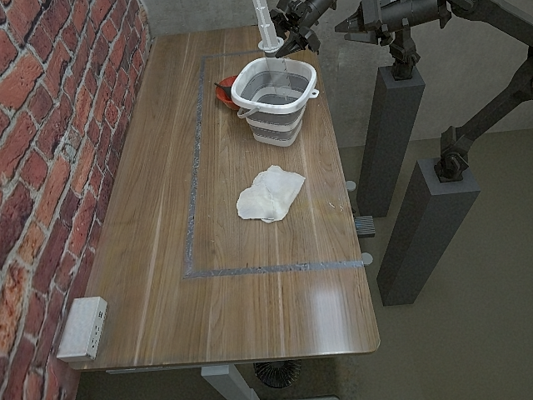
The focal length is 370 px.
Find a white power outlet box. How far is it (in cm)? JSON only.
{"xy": [85, 332], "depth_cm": 85.3}
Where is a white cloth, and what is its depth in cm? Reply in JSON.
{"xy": [251, 204], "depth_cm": 106.9}
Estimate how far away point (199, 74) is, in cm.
151.9
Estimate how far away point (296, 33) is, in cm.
92.3
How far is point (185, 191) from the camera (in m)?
1.146
